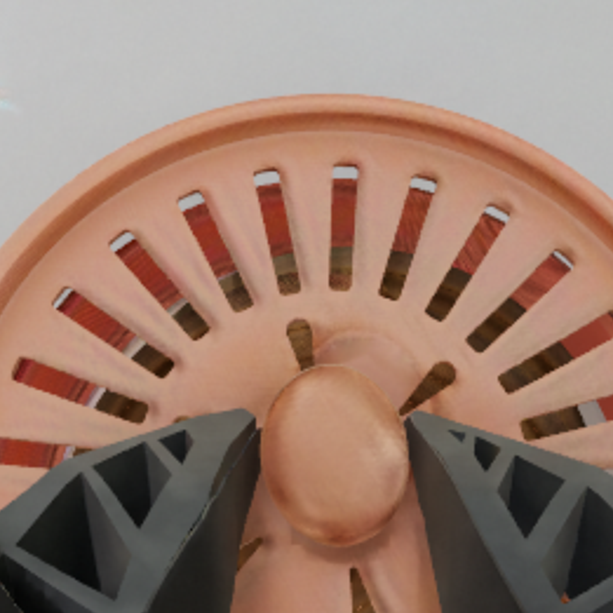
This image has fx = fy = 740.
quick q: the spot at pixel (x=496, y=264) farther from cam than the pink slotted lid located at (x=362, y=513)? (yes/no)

yes

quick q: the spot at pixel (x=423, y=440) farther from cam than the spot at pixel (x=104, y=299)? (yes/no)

no

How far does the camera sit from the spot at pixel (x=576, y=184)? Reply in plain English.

Somewhere near 14.7 centimetres.

